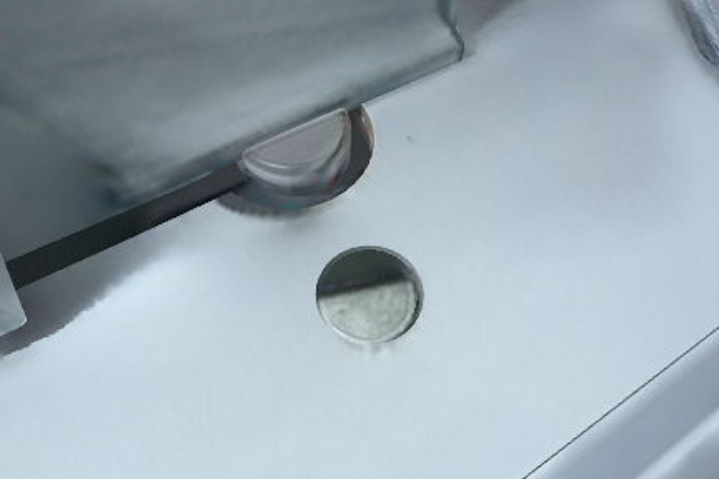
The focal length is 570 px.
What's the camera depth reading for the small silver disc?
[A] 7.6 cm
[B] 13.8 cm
B
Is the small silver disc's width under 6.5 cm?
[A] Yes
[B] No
A
